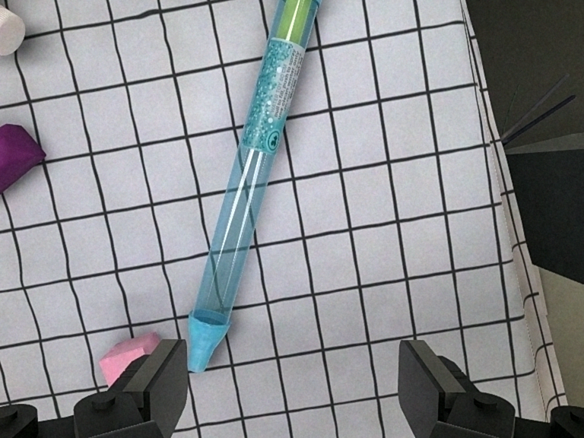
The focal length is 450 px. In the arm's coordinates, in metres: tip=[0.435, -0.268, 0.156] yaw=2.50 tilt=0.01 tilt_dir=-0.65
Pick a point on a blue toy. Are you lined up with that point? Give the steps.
Blue toy: pixel (296, 30)
Spot straight below the gripper: (294, 249)
Gap right in the image: about 0.000 m
Gap up in the image: about 0.160 m
Image right, in the arm's axes = (cos(yaw), sin(yaw)) = (cos(2.50), sin(2.50)) = (-0.801, 0.598)
Image up, in the arm's axes = (-sin(yaw), cos(yaw)) = (-0.598, -0.801)
Move = gap right * image right + gap up * image up = 0.000 * (-0.801, 0.598) + 0.160 * (-0.598, -0.801) = (-0.096, -0.128) m
Target = tip + move = (0.435, -0.268) + (-0.096, -0.128) = (0.339, -0.396) m
Distance to move = sqrt((-0.096)^2 + (-0.128)^2) = 0.160 m
Lined up (within 0.02 m)? 0.160 >= 0.02, so no
